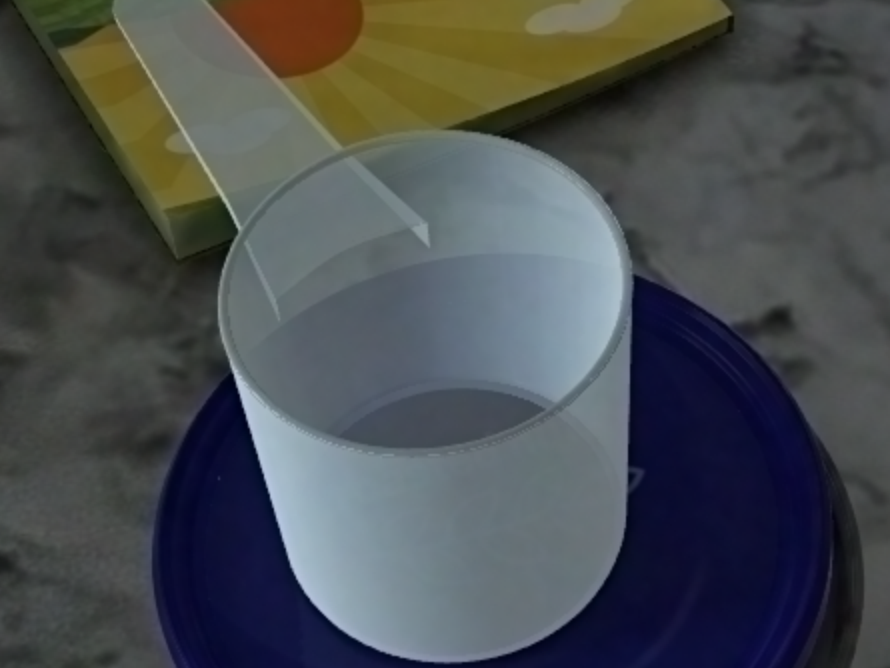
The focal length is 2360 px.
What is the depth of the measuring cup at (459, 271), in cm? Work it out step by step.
True size: about 4.7 cm
Edge pixels: (224, 347), (615, 221)
Size in the image = sqrt((615 - 224)^2 + (347 - 221)^2) = 411 px
Distance from the camera = focal length * true size / size in the image = 2360 * 4.7 / 411 = 27.0 cm
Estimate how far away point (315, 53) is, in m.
0.492
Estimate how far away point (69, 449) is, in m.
0.463
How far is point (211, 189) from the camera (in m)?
0.463
